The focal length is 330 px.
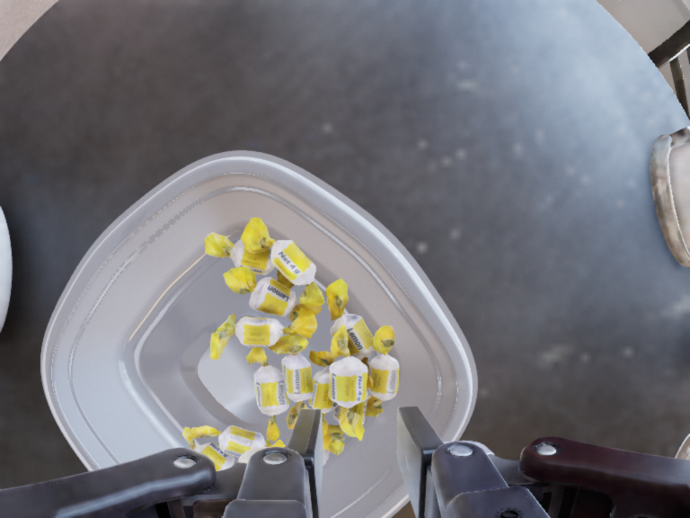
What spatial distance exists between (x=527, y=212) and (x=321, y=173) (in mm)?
140

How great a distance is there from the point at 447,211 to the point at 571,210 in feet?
0.361

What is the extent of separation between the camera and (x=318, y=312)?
167 mm

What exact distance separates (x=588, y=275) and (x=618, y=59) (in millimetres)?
290

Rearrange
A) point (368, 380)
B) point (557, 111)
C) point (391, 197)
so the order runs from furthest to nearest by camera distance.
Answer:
point (557, 111)
point (391, 197)
point (368, 380)

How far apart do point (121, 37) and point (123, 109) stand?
2.91 inches

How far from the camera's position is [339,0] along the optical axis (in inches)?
7.87

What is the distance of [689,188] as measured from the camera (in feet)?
0.643

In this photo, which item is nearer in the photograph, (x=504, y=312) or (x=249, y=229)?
(x=249, y=229)

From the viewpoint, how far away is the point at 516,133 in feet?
0.682

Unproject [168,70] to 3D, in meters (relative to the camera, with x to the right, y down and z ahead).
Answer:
(-0.118, -0.126, 0.177)

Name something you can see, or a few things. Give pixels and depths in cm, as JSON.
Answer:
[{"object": "sweet", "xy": [349, 383], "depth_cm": 14.7}]

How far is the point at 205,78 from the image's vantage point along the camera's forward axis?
0.180 m

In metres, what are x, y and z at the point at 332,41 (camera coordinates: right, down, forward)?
(-0.008, -0.148, 0.195)

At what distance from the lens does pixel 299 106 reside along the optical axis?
18.6 cm

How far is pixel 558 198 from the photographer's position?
8.19 inches

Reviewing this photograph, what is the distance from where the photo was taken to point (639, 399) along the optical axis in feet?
0.681

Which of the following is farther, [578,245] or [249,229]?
[578,245]
